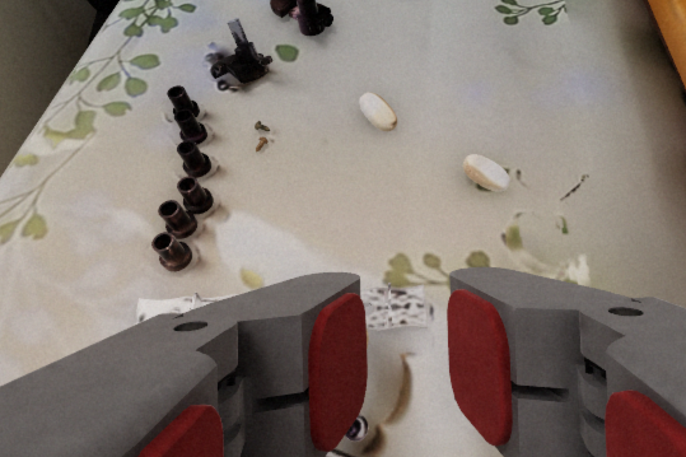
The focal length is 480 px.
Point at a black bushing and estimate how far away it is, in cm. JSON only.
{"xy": [192, 157], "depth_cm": 19.6}
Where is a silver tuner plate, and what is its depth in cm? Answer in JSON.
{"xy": [405, 312], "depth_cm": 16.9}
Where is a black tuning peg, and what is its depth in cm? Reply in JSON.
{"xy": [312, 21], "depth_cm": 24.6}
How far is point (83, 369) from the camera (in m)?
0.069
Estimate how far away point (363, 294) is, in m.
0.173
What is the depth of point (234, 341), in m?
0.088
